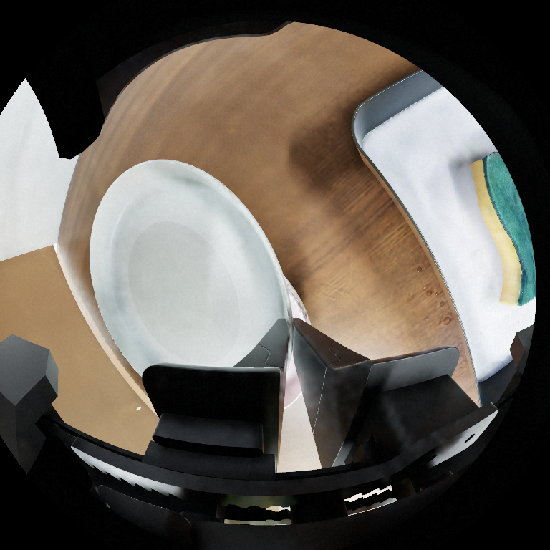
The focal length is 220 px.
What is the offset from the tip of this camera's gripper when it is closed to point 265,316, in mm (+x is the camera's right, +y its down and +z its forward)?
(-12, -4, 12)

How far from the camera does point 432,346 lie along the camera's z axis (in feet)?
0.498

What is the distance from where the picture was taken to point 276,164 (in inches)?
6.16

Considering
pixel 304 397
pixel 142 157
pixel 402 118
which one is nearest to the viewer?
pixel 304 397

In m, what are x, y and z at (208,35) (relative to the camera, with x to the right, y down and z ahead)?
(-0.005, -0.020, 0.009)

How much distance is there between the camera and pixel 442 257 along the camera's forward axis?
0.125 m

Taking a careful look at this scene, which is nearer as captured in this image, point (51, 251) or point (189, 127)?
point (189, 127)

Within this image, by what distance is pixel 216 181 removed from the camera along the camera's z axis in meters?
0.088

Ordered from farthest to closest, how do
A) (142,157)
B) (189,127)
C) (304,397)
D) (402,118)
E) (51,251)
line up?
(51,251) → (142,157) → (189,127) → (402,118) → (304,397)

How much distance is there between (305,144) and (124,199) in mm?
143

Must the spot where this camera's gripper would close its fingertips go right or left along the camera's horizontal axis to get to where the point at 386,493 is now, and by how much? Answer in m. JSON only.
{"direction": "right", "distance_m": 0.023}

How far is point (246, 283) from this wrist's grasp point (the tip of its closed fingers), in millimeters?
33

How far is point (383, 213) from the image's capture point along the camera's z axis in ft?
0.467

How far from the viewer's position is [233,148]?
16.3 cm

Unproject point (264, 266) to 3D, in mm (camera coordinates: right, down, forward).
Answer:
(-5, -5, 115)

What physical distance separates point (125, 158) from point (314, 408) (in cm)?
31.0

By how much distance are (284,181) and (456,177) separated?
0.132m

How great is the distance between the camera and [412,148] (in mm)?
113

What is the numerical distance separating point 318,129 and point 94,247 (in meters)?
0.206

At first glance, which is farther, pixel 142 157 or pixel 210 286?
pixel 142 157

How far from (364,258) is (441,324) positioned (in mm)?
92

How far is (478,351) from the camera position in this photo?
12.7 cm

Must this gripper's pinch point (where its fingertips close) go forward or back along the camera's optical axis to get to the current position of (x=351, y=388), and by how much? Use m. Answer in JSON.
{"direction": "back", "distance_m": 0.068}

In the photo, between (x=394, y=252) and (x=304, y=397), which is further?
(x=394, y=252)

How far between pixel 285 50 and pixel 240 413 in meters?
0.245

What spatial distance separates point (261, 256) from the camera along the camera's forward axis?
0.113 meters

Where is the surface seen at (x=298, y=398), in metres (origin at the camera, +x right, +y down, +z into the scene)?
(0.026, 0.132, 0.208)
